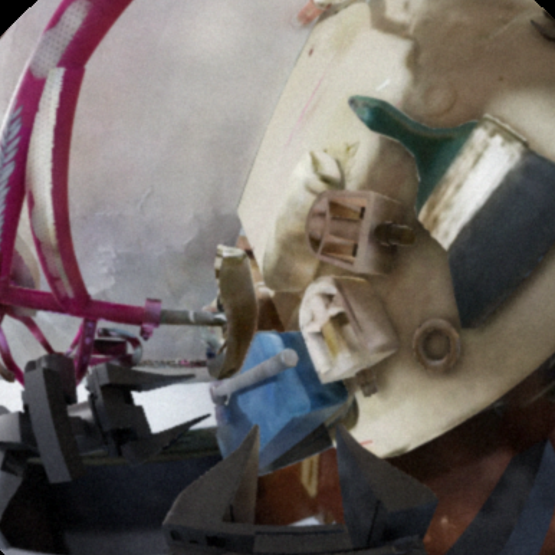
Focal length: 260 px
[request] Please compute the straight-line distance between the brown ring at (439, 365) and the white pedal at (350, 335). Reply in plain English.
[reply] Just about 7.2 cm.
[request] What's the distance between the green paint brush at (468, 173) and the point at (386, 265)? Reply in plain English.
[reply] I'd say 9.0 cm.
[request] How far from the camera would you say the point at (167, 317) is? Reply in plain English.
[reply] Roughly 31.4 cm from the viewpoint.
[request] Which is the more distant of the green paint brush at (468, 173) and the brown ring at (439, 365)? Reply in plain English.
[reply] The brown ring is farther.
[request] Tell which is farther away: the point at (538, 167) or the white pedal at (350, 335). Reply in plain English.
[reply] The white pedal at (350, 335) is deeper.
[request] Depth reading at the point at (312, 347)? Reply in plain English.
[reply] Approximately 21.7 cm.
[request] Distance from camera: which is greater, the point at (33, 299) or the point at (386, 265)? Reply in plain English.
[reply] the point at (33, 299)
